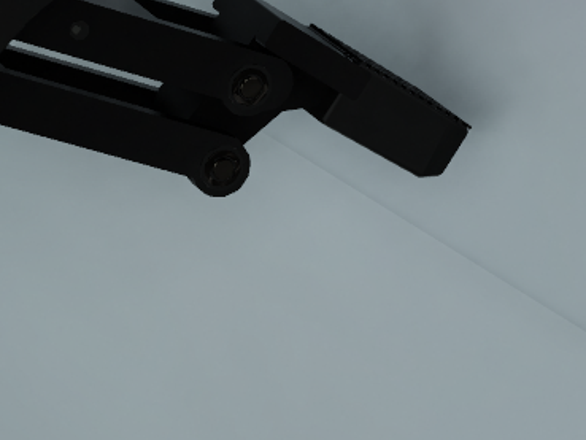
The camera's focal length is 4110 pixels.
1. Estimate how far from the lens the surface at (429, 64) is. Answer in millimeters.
Approximately 509 millimetres.
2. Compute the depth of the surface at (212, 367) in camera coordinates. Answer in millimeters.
Approximately 553 millimetres.
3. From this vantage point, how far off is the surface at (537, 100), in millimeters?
Approximately 503 millimetres.
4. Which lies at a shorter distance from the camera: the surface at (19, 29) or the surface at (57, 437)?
The surface at (19, 29).
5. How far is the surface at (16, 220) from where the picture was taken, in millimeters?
Approximately 559 millimetres.
